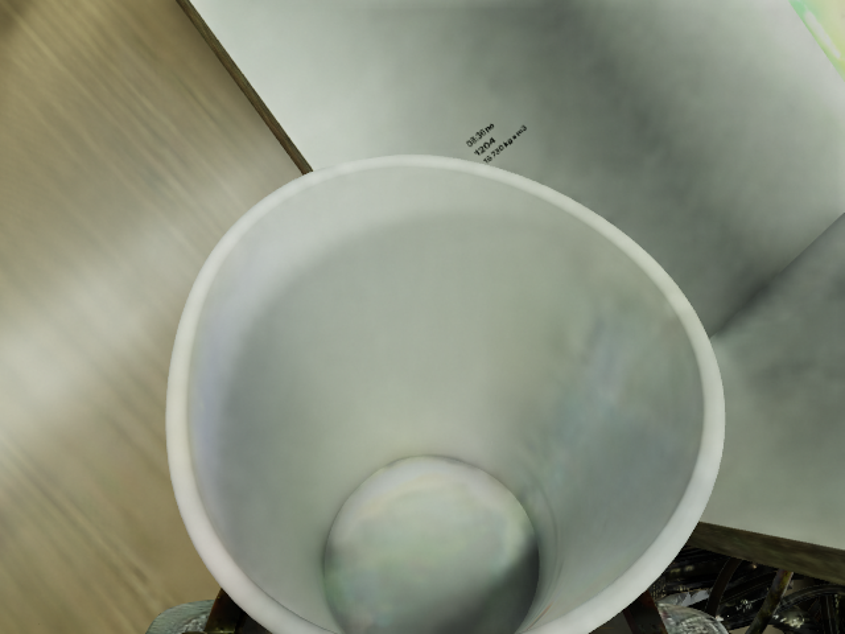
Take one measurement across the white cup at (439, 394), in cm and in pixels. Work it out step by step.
Actual size: about 8.2 cm
Endpoints: (166, 394), (723, 394)
Size in the image = 723 - 166 = 557 px
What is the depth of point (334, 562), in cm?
18.3
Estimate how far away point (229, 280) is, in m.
0.118
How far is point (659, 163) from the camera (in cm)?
33.9
